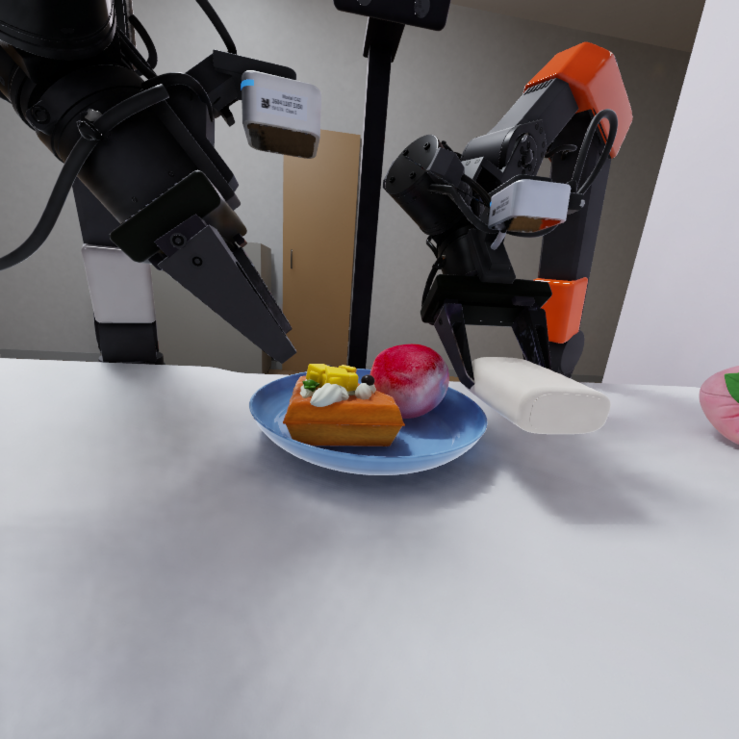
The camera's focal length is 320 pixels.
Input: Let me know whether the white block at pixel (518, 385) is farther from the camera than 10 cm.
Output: yep
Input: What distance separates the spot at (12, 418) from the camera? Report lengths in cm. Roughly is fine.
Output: about 26 cm
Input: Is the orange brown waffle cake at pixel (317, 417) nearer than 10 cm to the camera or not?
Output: nope
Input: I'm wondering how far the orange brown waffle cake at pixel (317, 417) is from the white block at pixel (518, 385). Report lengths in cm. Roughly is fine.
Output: about 14 cm
